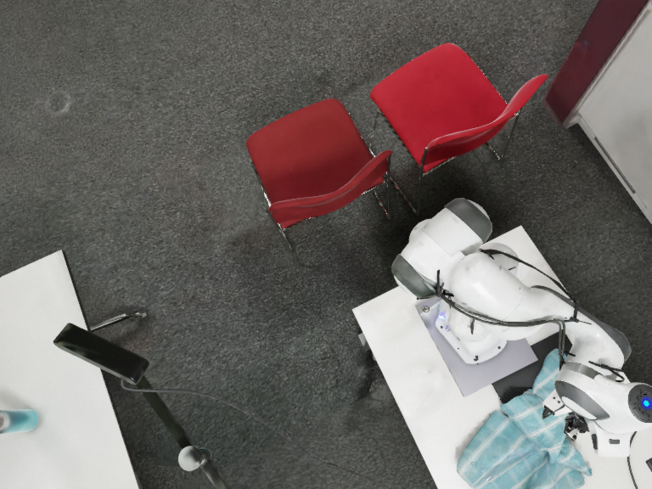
Now determine: the light blue cylinder at [15, 420] or the surface at [332, 368], which is farther from the camera? The surface at [332, 368].
Estimate how far from the lens the red chair at [452, 108] is. Report lengths in m. 2.2 metres.
How far away from the viewer does the surface at [227, 258] sit, in m? 2.6 metres.
Please report the distance between the lens and the surface at [212, 455]. Report lengths in m. 2.4 metres.
The surface at [283, 278] — depth, in m? 2.5 metres.
How far is it from the surface at [332, 368] over to the red chair at [452, 108], in m? 1.2 metres.
Depth of the surface at [181, 340] from the viewer, in m? 2.5 metres.
What's the z-distance of the surface at [446, 188] from the camera, in m? 2.6 metres.
